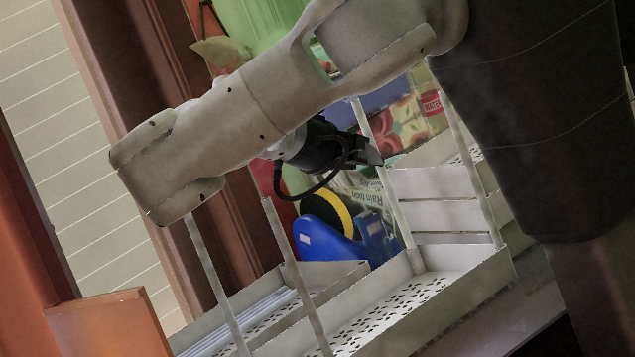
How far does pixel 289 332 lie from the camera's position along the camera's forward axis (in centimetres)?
246.4

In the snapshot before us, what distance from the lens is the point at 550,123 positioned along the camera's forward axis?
205.6 cm

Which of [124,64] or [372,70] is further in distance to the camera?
[124,64]

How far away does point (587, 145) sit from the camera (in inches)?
82.01

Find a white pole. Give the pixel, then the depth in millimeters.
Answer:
(456, 130), 2411 millimeters

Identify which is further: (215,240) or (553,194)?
(215,240)

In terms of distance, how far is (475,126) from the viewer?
212.0cm

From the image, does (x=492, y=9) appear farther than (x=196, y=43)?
No

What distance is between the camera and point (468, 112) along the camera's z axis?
2.112m

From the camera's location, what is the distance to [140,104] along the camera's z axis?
274.3 centimetres

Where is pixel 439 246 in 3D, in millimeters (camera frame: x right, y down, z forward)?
(174, 97, 2567)

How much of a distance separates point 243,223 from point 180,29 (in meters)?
0.315

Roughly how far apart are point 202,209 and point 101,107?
8.98 inches

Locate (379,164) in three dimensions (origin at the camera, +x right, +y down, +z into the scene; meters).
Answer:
(0.087, -0.020, 2.508)

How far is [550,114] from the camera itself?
2052 millimetres

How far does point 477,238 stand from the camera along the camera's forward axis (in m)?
2.551

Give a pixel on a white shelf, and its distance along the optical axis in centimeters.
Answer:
[460,293], 240.0 centimeters

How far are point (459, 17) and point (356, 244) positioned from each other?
0.747 m

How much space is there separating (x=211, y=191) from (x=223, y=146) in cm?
6.5
